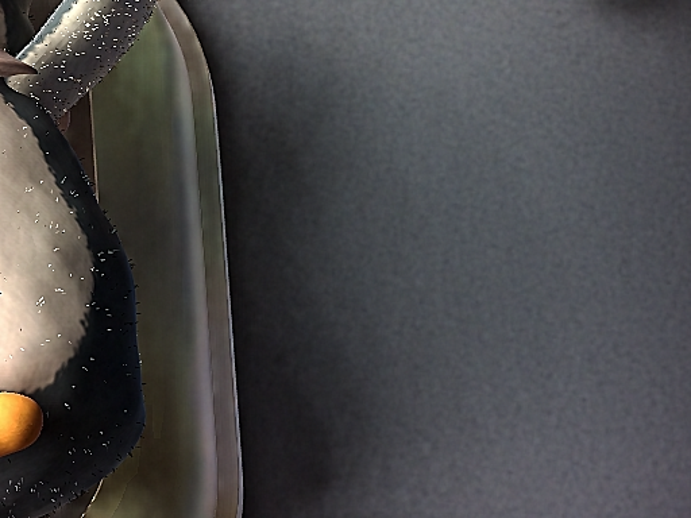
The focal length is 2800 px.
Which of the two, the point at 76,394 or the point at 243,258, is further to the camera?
the point at 243,258

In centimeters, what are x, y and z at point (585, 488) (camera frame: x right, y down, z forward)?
(7.8, 7.5, 91.0)

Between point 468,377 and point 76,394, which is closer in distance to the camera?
point 76,394

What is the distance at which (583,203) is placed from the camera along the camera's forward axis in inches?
37.38

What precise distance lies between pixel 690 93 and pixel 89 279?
27.6 centimetres

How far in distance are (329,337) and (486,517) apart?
0.262 feet

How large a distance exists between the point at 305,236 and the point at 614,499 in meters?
0.136

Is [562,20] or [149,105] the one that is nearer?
[149,105]

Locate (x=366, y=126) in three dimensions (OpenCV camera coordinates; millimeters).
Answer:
(7, -45, 958)

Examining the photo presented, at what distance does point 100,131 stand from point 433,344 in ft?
0.433

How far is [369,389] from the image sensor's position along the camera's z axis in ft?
3.020

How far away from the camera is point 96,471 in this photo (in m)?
0.801

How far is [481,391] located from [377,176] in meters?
0.085

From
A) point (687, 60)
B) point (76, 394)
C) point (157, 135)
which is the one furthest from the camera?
point (687, 60)

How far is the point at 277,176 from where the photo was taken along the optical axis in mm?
949

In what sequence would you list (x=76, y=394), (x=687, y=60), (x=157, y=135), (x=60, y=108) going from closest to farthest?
(x=76, y=394)
(x=60, y=108)
(x=157, y=135)
(x=687, y=60)

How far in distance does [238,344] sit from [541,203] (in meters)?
0.115

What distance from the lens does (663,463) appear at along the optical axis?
0.914 metres

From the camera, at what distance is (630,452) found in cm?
91.5

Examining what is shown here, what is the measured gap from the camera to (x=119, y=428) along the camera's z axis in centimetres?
78.7

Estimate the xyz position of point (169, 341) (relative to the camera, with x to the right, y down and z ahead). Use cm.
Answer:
(-5.5, 2.6, 87.4)

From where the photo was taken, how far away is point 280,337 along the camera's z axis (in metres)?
0.926

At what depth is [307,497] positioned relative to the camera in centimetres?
90.5
